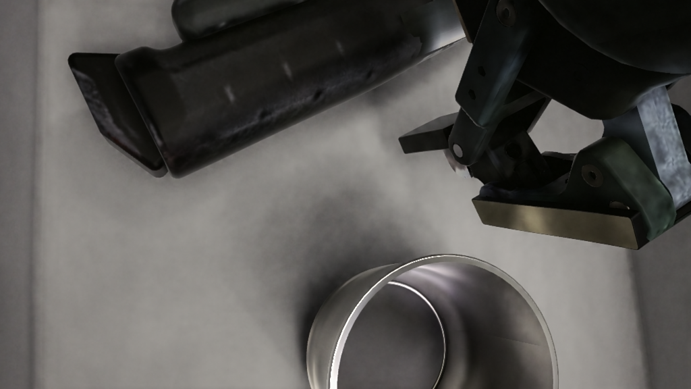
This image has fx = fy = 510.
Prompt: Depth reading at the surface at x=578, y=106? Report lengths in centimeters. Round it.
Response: The surface at x=578, y=106 sits about 11 cm away.

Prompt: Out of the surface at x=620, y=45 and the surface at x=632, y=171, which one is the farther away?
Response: The surface at x=632, y=171, by depth.

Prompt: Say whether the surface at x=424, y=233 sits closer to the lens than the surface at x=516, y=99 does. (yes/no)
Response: no

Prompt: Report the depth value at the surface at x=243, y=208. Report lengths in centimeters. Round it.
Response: Roughly 21 cm from the viewpoint.

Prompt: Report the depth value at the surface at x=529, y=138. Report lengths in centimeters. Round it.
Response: The surface at x=529, y=138 sits about 16 cm away.

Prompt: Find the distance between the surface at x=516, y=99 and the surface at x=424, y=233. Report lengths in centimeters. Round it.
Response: Somewhere around 10 cm.

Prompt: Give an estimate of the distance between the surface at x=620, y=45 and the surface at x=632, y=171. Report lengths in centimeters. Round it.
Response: About 4 cm.

